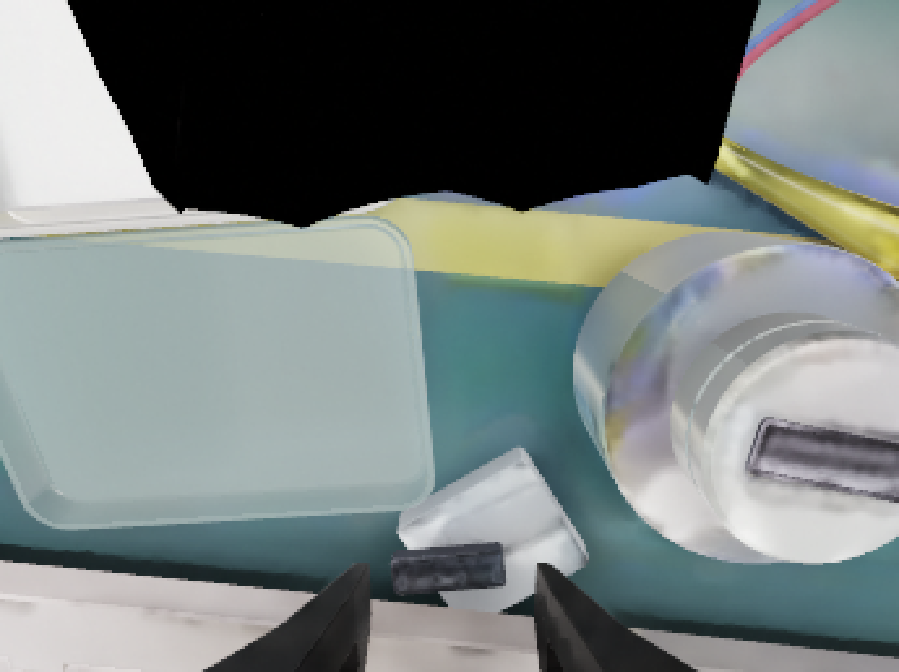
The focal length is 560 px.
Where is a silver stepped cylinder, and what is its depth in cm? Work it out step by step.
Location: (777, 324)
Edges: (871, 263), (871, 548)
Size in pixels = 548 - 263 = 285 px
Actual size ≈ 4.5 cm
Depth = focal length × actual size / size in pixels = 560 × 4.5 / 285 = 8.8 cm
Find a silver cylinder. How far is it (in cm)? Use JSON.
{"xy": [845, 467], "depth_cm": 8.3}
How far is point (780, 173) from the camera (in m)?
0.109
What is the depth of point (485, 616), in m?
0.124
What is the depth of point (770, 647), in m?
0.126
